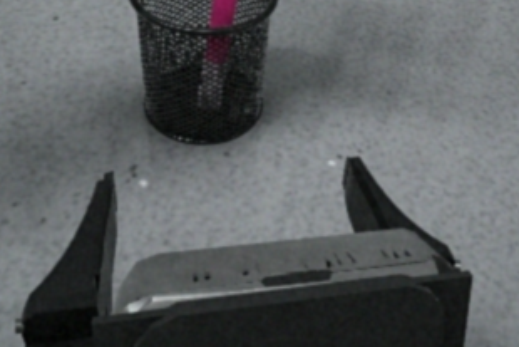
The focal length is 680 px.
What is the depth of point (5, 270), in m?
0.371
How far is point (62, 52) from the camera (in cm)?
51.0
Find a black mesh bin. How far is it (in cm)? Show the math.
Position in the image: (240, 118)
Edges: (141, 47), (267, 47)
Apparent size = 267 - 141 = 126 px
Actual size ≈ 7.9 cm
Distance from the camera = focal length · actual size / apparent size = 680 · 7.9 / 126 = 42.6 cm
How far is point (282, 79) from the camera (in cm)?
52.2
